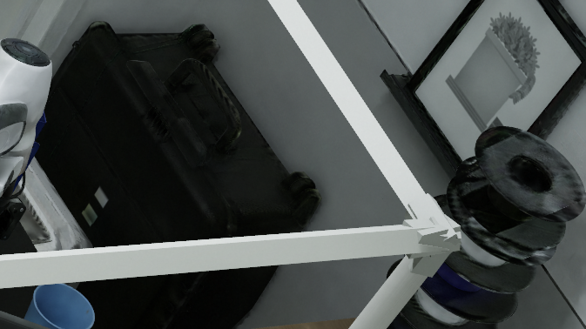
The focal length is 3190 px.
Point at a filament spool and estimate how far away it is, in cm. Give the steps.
Location: (508, 202)
Edge pixels: (474, 155), (566, 221)
Span in the image = sqrt((566 - 474)^2 + (221 - 155)^2) = 113 px
Physical span ≈ 17.5 cm
Depth = focal length * physical span / span in the image = 3190 * 17.5 / 113 = 494.0 cm
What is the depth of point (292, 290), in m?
5.685
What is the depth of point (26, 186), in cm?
549.3
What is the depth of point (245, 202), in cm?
553.0
